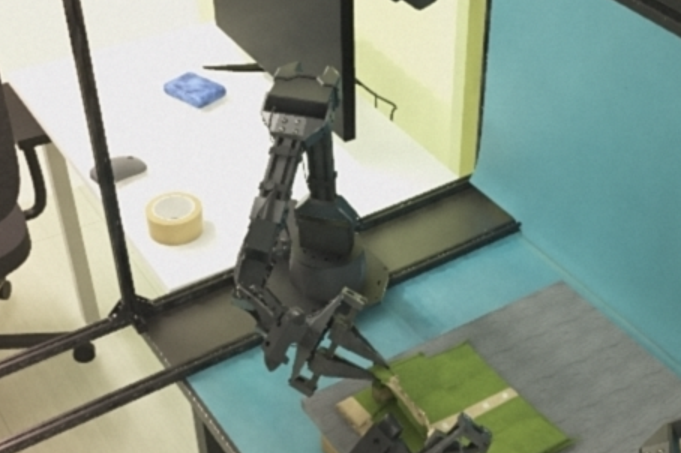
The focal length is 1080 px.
Which is at a greater distance from the camera, the tape roll @ (159, 233) or the blue rectangular block @ (197, 93)?
=> the blue rectangular block
Can you estimate how wide the tape roll @ (159, 233) actually is?
=> 0.10 meters
Give the 3D distance separating the blue rectangular block @ (197, 93) and the tape roll @ (159, 233).
=> 0.50 meters
